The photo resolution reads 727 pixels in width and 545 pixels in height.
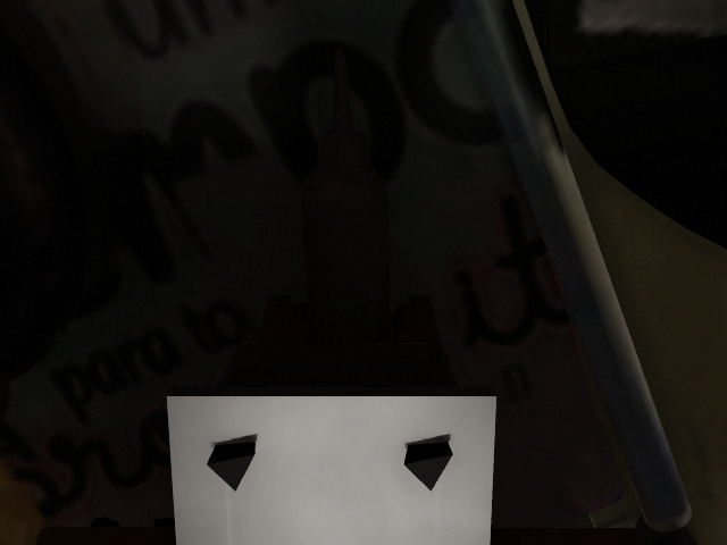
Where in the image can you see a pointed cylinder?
(340,313)

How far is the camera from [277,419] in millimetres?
68

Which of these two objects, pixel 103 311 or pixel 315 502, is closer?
pixel 315 502

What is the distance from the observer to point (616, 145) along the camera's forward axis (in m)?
0.16

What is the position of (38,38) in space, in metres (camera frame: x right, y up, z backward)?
(-0.060, 0.043, -0.152)

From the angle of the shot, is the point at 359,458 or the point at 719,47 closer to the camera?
the point at 359,458

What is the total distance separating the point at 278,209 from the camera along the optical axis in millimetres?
163

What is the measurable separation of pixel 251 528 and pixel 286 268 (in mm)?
100

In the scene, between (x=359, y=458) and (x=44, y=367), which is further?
(x=44, y=367)

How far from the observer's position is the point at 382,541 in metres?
0.07

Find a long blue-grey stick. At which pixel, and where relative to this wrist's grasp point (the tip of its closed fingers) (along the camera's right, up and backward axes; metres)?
(601, 340), offset (0.050, -0.003, -0.005)

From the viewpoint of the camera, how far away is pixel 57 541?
3.99 inches

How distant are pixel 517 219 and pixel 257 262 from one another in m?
0.05

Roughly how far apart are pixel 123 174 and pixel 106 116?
0.038 feet

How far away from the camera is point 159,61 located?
15.3 centimetres

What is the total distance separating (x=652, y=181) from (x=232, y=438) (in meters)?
0.12

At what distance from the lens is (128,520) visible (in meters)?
0.19

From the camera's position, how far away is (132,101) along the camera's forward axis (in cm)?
15.6

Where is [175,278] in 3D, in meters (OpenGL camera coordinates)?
(-0.038, -0.001, -0.169)
